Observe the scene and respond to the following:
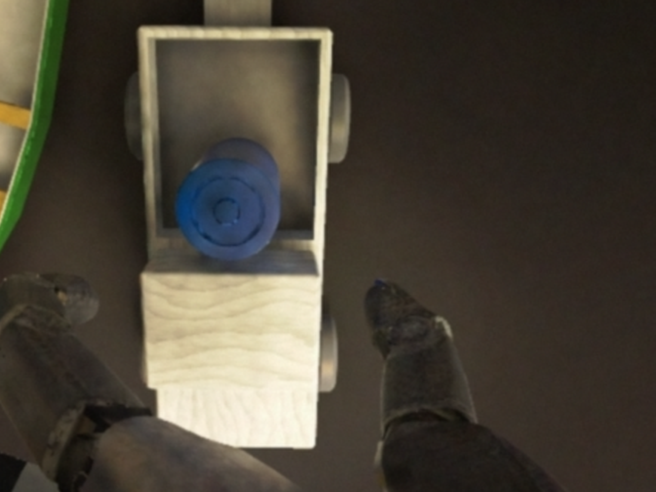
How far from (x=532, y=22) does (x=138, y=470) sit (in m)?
0.25

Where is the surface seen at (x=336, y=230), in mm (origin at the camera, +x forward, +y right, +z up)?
(292, 4, 7)

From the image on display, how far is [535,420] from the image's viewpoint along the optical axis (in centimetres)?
33.0

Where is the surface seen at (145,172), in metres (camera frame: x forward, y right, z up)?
(0.228, -0.070, 0.028)

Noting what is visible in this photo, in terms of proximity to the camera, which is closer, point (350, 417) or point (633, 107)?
point (633, 107)

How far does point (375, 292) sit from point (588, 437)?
21.2cm

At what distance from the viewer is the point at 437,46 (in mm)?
273

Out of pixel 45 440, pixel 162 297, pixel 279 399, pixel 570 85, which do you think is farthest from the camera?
pixel 570 85

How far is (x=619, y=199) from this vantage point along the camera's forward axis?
0.30m

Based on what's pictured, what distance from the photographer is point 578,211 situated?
0.983 ft

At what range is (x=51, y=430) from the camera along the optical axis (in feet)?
0.35

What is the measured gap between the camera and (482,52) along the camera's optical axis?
10.86 inches

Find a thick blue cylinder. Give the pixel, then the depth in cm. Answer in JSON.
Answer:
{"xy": [215, 203], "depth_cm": 19.1}

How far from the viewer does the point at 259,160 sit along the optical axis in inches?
8.06

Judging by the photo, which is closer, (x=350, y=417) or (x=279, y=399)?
(x=279, y=399)

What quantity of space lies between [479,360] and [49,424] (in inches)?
9.75

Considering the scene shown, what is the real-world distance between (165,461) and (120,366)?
9.00 inches

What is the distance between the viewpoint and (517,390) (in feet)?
1.06
